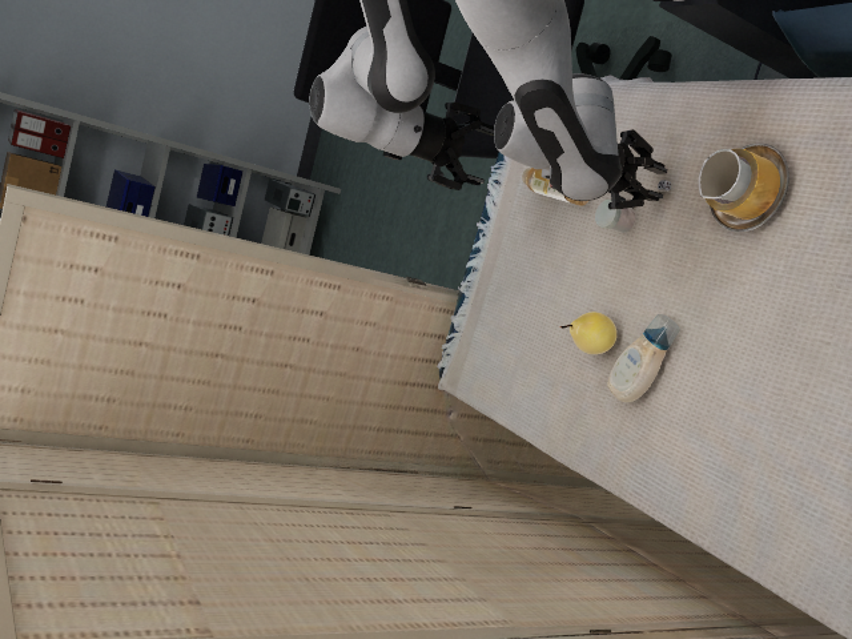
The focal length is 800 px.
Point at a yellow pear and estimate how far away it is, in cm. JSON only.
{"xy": [589, 330], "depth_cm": 139.6}
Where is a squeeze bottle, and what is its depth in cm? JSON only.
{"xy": [642, 370], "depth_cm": 132.1}
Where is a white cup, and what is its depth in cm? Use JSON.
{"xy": [720, 179], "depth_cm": 124.3}
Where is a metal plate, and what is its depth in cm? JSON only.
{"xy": [767, 214], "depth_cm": 120.9}
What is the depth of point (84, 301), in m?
1.539
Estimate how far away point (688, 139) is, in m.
1.369
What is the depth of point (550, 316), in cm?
159.2
